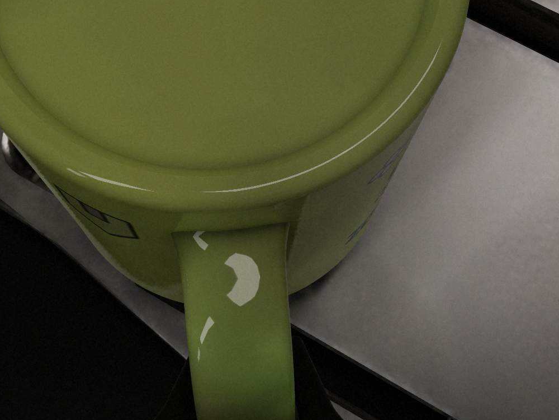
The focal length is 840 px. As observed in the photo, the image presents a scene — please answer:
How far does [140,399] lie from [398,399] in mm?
77

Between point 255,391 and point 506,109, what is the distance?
13.3cm

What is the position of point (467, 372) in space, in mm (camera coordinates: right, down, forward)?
(50, 43, 225)

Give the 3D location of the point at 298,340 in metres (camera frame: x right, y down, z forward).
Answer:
(0.004, 0.027, 0.176)

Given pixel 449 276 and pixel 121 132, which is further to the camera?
pixel 449 276

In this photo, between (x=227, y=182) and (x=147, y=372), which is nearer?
(x=227, y=182)

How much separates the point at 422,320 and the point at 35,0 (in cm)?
13.9

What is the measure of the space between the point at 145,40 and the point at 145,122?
0.014 metres

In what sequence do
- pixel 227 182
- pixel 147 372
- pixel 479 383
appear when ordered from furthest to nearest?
pixel 147 372, pixel 479 383, pixel 227 182

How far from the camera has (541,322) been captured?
22.6cm

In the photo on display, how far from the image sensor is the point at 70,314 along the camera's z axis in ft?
0.840

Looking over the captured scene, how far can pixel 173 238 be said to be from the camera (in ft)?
0.448

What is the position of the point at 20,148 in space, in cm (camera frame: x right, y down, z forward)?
(-3.9, -0.9, 12.6)

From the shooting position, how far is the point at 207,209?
0.402 feet

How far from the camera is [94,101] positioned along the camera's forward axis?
5.02 inches

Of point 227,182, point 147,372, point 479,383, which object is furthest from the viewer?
point 147,372

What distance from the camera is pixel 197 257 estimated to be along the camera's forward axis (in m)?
0.134

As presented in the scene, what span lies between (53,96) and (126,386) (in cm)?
14.3

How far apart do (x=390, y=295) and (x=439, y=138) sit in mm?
46

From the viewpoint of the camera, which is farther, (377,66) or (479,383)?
(479,383)

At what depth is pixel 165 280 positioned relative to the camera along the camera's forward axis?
185 mm

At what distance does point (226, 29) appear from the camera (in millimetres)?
131

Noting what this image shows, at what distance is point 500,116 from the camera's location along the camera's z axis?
23.5 centimetres
